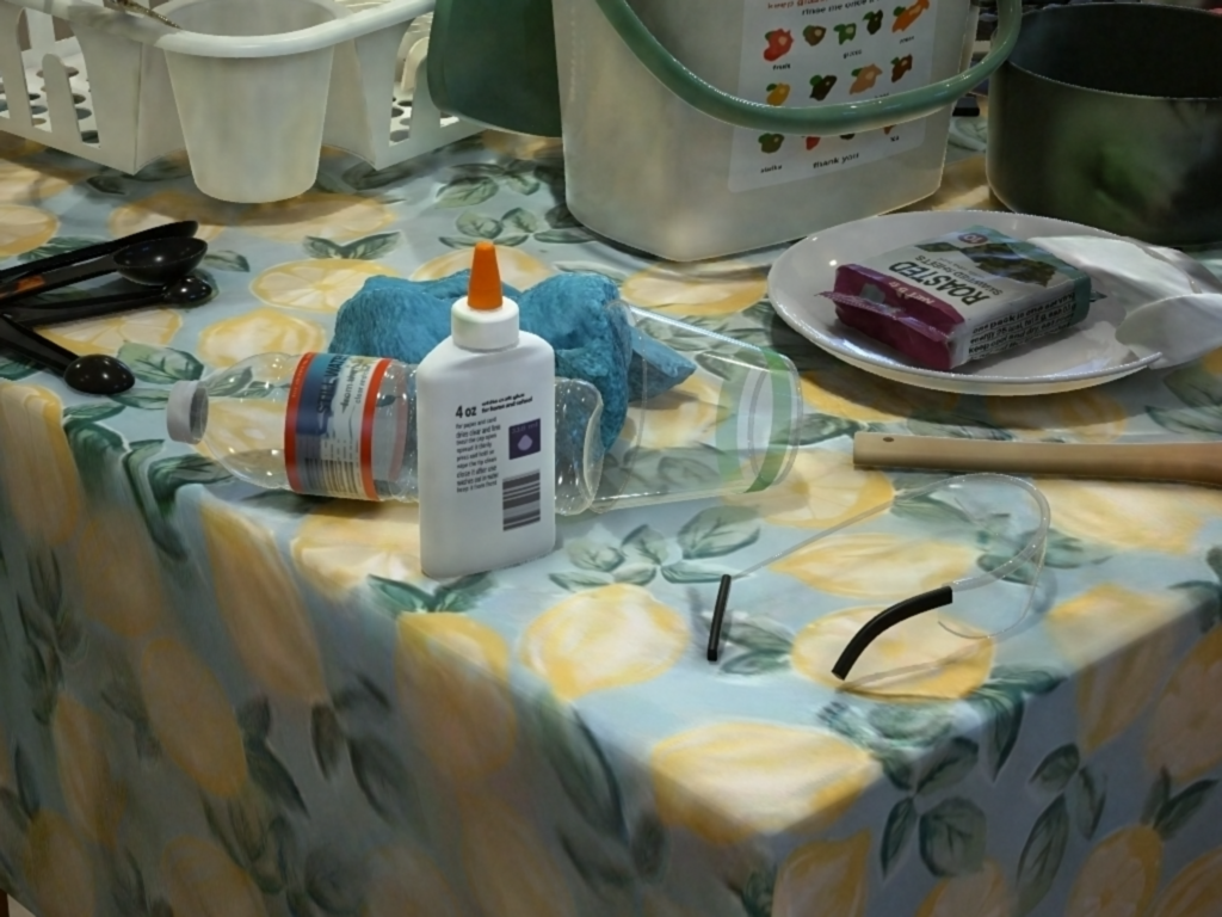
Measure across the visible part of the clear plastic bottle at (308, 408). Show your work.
True span ≈ 6.3 cm
Edges: (301, 493), (313, 352)
Span in the image = sqrt((313 - 301)^2 + (493 - 352)^2) = 142 px
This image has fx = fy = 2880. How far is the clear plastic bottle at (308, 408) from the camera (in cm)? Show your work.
Distance = focal length * true span / span in the image = 2880 * 6.3 / 142 = 127.8 cm
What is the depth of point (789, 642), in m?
1.193
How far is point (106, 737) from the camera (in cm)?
143.0
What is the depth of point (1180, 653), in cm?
123.4
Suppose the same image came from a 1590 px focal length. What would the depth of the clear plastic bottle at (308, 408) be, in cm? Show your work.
Distance = focal length * true span / span in the image = 1590 * 6.3 / 142 = 70.5 cm
